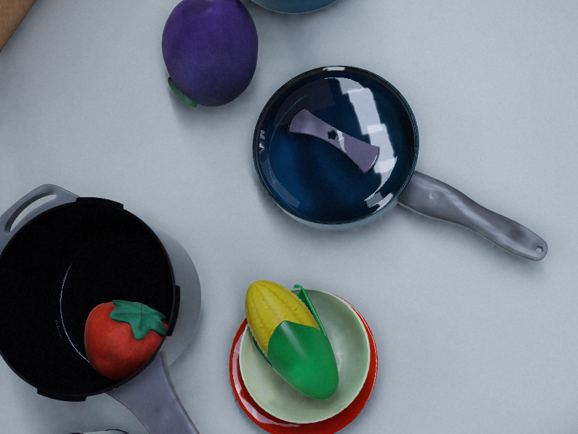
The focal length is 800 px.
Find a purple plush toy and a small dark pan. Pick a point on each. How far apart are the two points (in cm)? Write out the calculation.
Purple plush toy: pixel (201, 25), depth ≈ 53.3 cm
Small dark pan: pixel (423, 198), depth ≈ 52.9 cm
Difference across the image ≈ 18.7 cm
Depth difference = 53.3 - 52.9 = 0.4 cm
Total distance = sqrt(difference across the image^2 + depth difference^2) = sqrt(18.7^2 + 0.4^2) = 18.7 cm
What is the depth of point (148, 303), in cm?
54.4
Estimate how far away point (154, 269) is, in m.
0.548
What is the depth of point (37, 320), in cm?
52.5
